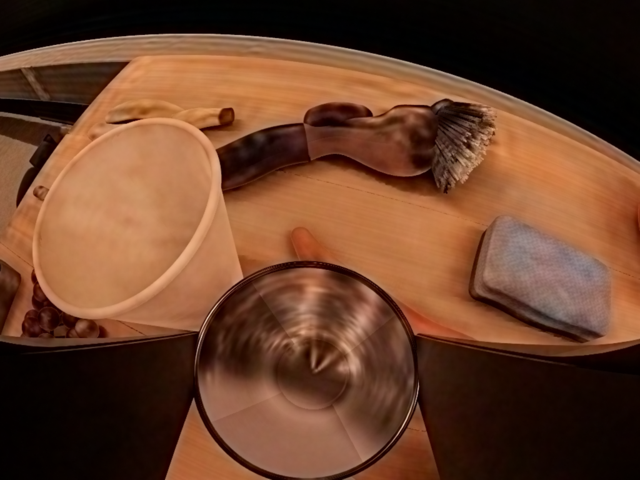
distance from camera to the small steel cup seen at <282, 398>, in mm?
147 millimetres

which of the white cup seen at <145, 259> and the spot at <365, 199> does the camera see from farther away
the spot at <365, 199>

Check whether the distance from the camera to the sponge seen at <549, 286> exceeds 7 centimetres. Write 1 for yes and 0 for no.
1

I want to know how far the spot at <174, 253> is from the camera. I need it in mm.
203 millimetres

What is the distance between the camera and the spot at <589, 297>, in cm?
16.5 centimetres

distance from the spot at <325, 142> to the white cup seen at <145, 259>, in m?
0.146 metres

